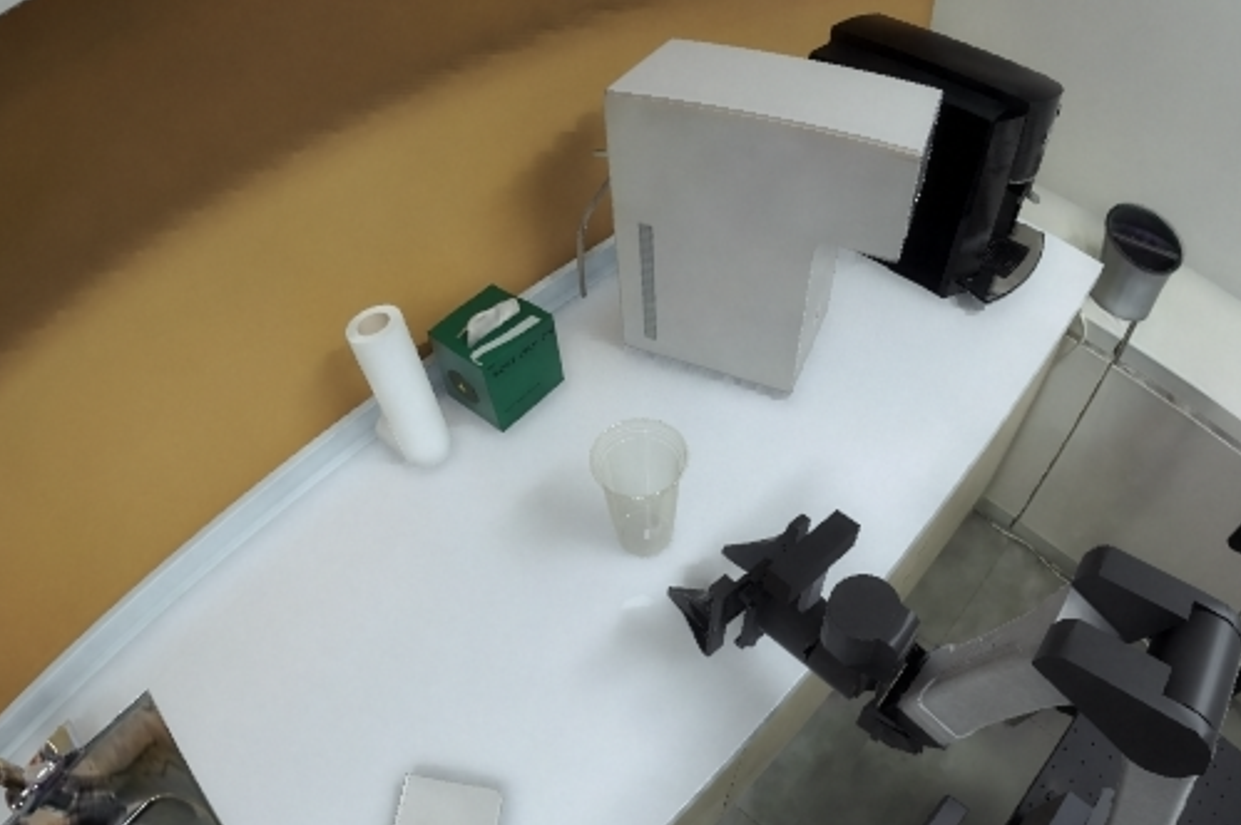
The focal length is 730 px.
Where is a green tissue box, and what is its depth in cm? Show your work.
Pixel: (535, 364)
Opposite edges: (460, 308), (539, 400)
Span in pixels = √((539 - 460)² + (400 - 308)²) = 121 px
True span ≈ 15.5 cm
Depth = focal length × true span / span in pixels = 730 × 15.5 / 121 = 93.5 cm
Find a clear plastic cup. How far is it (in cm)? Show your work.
Pixel: (650, 498)
Opposite edges: (601, 487), (678, 487)
Span in pixels = 678 - 601 = 77 px
True span ≈ 7.5 cm
Depth = focal length × true span / span in pixels = 730 × 7.5 / 77 = 71.1 cm
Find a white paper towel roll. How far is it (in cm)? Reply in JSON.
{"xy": [401, 426], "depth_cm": 81.1}
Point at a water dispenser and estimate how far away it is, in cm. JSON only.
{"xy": [712, 279], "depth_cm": 81.1}
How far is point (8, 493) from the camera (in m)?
0.550
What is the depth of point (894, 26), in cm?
90.2
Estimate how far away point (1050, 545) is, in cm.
167.4
